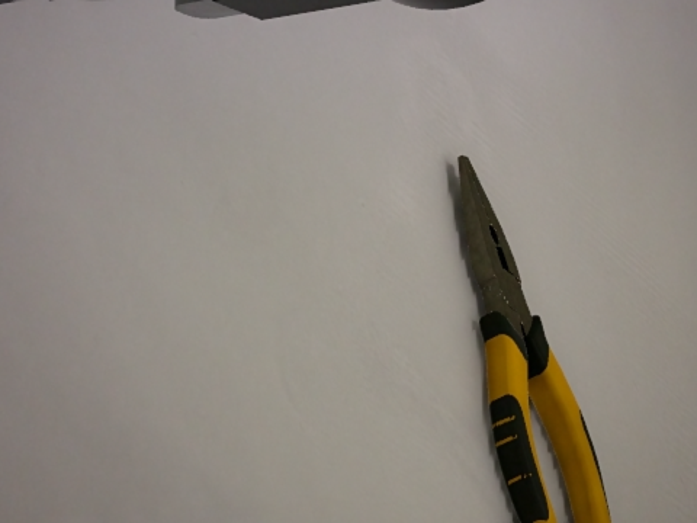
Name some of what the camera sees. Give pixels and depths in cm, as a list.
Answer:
- yellow handled pliers (517,359): 145.0 cm

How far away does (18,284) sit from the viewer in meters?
1.216

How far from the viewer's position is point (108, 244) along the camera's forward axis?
1.269 m

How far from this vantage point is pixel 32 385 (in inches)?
47.23

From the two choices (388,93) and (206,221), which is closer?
(206,221)

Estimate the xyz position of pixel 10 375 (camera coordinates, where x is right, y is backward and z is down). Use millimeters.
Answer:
(-109, -1192, 37)

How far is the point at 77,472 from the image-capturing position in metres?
1.201

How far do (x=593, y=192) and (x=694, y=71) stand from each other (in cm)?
16.3

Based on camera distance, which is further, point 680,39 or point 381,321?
point 680,39

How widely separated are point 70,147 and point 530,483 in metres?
0.256

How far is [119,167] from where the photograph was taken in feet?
4.245

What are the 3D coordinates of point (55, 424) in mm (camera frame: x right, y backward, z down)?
(-95, -1202, 53)

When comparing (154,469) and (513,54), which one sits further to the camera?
(513,54)

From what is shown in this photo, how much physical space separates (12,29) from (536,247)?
332 mm

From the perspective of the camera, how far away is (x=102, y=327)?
49.05 inches

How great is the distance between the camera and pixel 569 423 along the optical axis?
146.8 centimetres

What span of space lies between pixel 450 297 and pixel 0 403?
314mm

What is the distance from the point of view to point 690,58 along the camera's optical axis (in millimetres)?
1739
